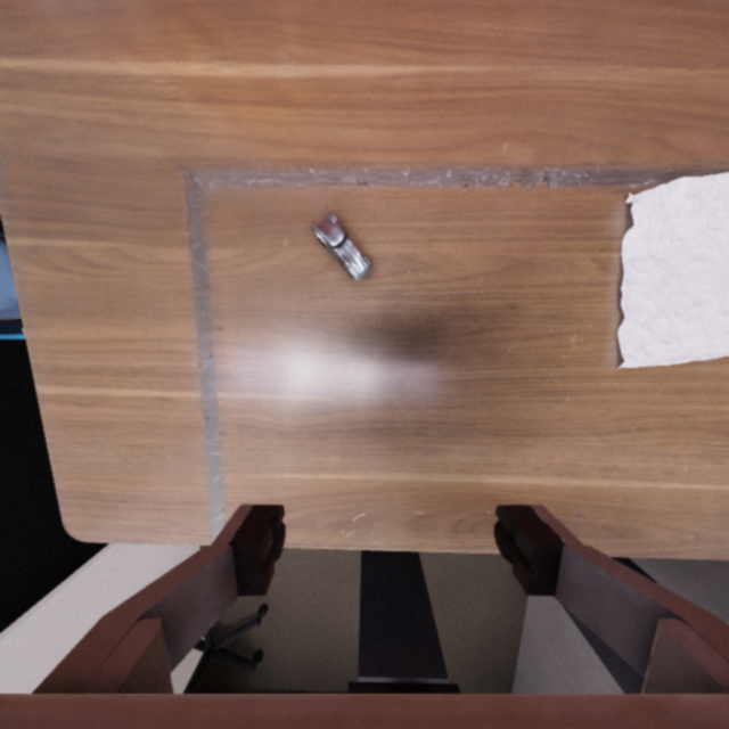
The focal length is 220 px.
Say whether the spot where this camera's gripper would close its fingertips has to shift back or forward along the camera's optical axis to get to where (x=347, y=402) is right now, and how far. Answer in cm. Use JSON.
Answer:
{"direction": "forward", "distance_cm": 19.1}

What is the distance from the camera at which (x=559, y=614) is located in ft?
3.734

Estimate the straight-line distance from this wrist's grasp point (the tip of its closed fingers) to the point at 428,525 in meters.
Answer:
0.281

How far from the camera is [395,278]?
0.252 m

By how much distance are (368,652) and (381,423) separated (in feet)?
1.371

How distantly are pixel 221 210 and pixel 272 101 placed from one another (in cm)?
12.0

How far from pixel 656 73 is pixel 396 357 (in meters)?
0.382

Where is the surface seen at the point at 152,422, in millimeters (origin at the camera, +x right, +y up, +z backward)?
(-271, -73, -281)

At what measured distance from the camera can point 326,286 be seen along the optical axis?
0.254 meters

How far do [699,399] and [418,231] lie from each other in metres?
0.399

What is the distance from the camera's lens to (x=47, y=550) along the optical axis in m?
1.035

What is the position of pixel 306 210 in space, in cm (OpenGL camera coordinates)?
(-6.3, 17.0, -24.2)

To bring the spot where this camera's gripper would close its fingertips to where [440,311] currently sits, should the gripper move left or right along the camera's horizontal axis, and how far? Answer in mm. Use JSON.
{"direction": "right", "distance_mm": 79}

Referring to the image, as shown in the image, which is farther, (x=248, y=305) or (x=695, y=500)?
(x=695, y=500)

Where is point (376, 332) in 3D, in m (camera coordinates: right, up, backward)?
(0.014, 0.038, -0.261)

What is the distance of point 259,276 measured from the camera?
0.253 metres

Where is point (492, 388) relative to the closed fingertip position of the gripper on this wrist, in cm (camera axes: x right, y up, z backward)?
(14.8, 2.7, -18.7)

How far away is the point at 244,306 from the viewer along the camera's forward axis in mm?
258

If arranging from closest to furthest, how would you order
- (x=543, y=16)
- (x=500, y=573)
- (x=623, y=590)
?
1. (x=623, y=590)
2. (x=543, y=16)
3. (x=500, y=573)

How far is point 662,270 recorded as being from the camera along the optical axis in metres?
0.242

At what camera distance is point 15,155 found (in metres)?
0.237

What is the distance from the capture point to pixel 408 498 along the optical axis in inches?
11.54

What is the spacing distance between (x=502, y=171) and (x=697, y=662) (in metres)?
0.336

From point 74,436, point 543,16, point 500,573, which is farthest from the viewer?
point 500,573

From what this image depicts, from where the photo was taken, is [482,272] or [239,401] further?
[239,401]

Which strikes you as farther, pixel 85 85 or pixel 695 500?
pixel 695 500

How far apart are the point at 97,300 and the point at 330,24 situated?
38.5 cm
